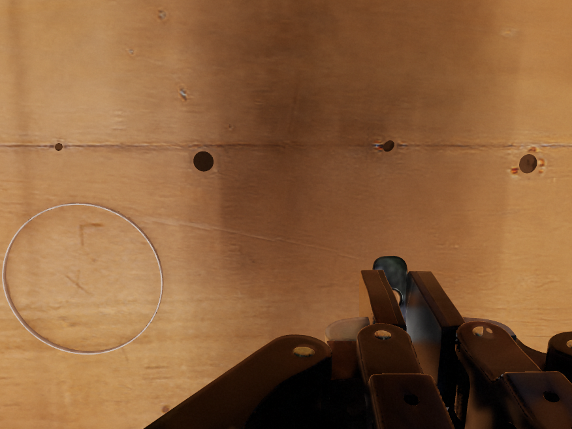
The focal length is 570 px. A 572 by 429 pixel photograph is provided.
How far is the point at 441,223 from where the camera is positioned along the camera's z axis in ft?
0.92

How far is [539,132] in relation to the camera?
272 mm

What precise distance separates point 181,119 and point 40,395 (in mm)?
163

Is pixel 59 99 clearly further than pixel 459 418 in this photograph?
Yes

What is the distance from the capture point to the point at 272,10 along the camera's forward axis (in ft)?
0.86

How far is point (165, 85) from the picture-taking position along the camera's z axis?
0.27 m

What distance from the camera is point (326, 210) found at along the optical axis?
0.28 meters

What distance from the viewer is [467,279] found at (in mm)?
287

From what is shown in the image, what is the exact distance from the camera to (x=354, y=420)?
4.77 inches

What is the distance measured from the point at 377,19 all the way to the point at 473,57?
0.05 m

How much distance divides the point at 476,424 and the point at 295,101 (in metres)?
0.19

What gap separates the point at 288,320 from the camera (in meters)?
0.29

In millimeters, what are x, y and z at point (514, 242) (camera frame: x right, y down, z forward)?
(116, 14, 283)

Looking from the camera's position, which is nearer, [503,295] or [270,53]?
[270,53]

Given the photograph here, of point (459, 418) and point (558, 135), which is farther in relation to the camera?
point (558, 135)

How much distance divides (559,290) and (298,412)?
0.22 m

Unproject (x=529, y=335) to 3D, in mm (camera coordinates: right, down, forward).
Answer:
(128, 64, 293)
